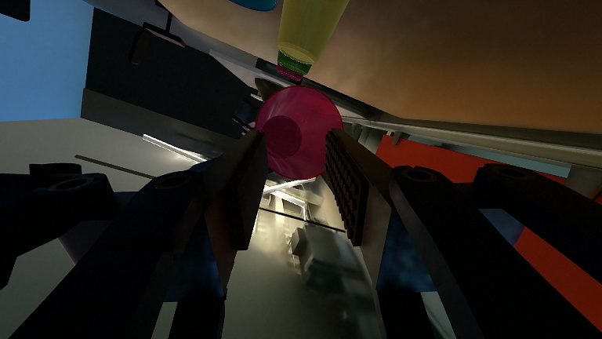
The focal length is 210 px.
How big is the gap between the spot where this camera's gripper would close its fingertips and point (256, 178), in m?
0.03

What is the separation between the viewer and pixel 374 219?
0.05 metres

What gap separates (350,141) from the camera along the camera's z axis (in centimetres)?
7.6

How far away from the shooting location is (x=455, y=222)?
0.03 metres

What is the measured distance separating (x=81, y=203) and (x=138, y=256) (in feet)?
0.07

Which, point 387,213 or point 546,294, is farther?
point 387,213

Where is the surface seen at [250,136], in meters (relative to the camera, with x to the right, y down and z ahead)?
(-0.021, -0.013, 0.084)

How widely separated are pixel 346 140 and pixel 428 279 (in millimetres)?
50

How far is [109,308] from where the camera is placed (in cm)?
1.7

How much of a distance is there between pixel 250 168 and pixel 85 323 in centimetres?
4.7

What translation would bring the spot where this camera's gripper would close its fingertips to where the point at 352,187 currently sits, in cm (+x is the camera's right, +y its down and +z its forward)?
(1.6, 1.3, -4.7)

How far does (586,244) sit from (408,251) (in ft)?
0.07

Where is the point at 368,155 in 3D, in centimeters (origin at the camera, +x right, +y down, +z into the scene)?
(2.1, -0.4, 6.2)

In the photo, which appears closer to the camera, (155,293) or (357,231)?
(155,293)

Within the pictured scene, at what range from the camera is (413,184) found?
36 mm

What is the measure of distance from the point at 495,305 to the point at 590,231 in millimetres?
21

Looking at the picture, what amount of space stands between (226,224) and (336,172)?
4.0cm

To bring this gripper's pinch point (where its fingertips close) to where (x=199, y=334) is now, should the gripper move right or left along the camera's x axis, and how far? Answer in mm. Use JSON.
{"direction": "left", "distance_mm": 17}

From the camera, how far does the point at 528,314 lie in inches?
0.64

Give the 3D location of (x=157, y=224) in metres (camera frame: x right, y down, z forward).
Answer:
(-0.019, 0.007, 0.027)

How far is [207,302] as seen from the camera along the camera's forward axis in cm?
4.5

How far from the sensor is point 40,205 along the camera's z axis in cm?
3.3

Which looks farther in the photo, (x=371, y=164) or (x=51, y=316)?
(x=371, y=164)

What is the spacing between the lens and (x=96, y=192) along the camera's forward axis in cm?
3.7
